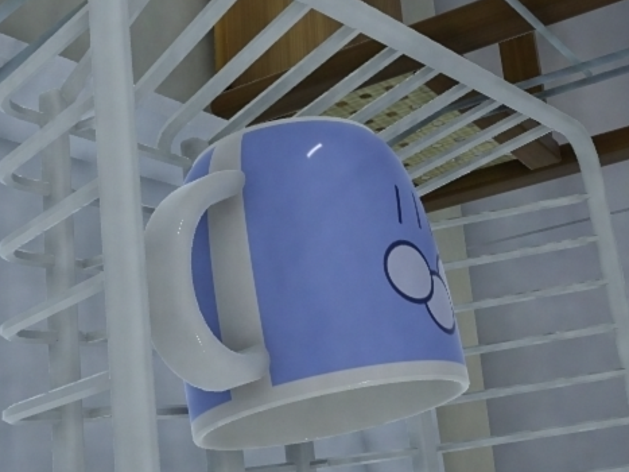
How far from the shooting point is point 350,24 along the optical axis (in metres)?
0.32

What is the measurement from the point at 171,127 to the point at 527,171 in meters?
0.28

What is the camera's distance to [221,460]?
1.032ft

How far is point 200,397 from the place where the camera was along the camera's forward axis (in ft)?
0.91

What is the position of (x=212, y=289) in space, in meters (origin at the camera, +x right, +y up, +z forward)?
(-0.029, -0.015, 0.276)

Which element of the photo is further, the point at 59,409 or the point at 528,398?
the point at 528,398

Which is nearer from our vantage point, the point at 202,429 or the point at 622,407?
the point at 202,429

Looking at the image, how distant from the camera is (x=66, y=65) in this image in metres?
0.33

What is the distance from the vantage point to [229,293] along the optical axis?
27.1 centimetres

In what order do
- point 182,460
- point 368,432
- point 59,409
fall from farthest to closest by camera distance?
point 368,432 → point 182,460 → point 59,409

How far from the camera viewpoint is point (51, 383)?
269 millimetres

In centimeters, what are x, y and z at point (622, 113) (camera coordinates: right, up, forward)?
(21.2, 8.4, 64.7)

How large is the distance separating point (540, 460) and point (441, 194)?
19.4cm

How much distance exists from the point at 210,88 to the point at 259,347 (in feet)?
0.32

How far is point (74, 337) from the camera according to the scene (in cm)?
27.2

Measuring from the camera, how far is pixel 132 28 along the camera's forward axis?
1.379 ft

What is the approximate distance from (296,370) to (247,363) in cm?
1.5
